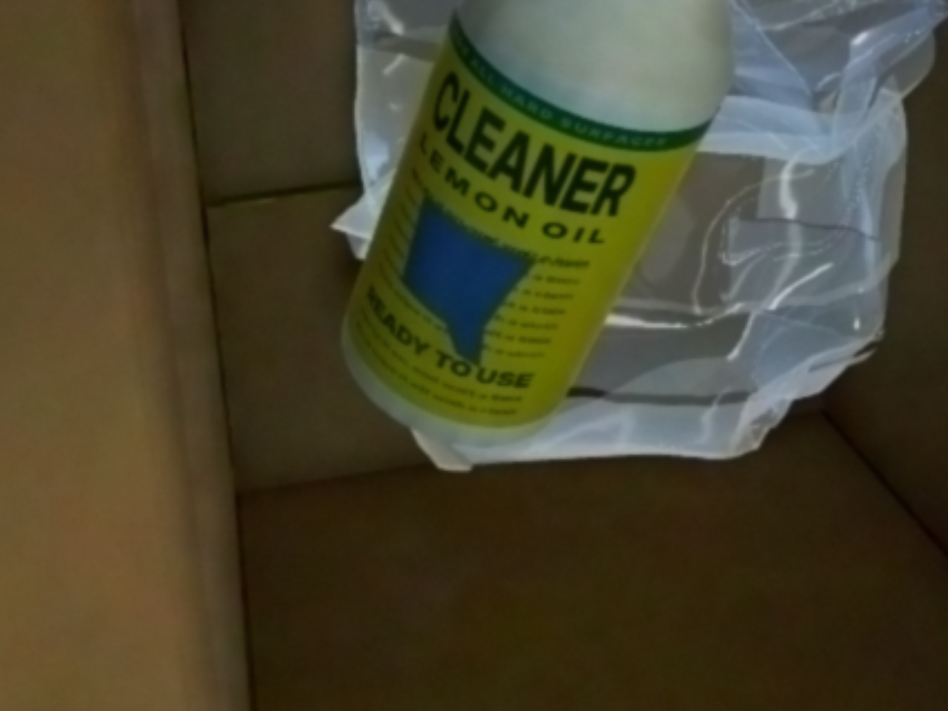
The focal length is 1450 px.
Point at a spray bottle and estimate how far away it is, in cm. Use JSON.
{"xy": [636, 72], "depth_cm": 31.0}
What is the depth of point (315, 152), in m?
0.432
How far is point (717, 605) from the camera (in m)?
0.400
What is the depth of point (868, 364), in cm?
45.2
